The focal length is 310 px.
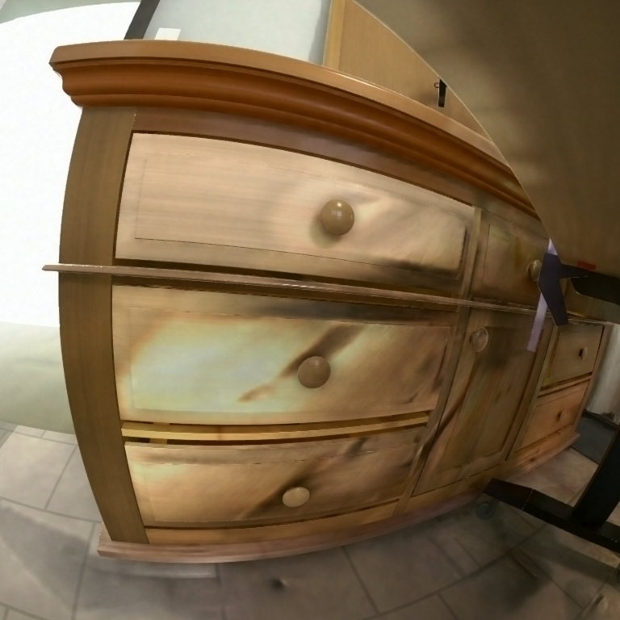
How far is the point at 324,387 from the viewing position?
1.413 ft

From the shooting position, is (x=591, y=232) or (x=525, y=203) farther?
(x=525, y=203)

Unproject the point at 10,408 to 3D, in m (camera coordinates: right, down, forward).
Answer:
(-1.103, 0.364, 0.705)

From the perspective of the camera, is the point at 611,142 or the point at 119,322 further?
the point at 119,322

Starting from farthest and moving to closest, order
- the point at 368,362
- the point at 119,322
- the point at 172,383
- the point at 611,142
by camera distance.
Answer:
the point at 368,362, the point at 172,383, the point at 119,322, the point at 611,142

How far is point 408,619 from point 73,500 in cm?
80.4

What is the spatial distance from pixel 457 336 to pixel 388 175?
304mm

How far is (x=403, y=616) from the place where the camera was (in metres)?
0.372

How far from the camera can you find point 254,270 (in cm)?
80.1

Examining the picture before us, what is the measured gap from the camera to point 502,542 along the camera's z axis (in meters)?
0.537

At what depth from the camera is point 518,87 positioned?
2.90 inches

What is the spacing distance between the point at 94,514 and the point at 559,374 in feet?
4.331

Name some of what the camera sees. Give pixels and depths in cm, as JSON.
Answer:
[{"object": "wooden drawer", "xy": [565, 360], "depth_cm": 71.0}]

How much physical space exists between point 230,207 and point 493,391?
2.136ft

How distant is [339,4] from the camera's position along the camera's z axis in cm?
63.1

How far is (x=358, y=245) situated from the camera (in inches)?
15.79

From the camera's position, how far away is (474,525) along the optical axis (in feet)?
2.035

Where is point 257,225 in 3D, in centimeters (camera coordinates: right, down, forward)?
(-6.3, -10.0, 35.4)
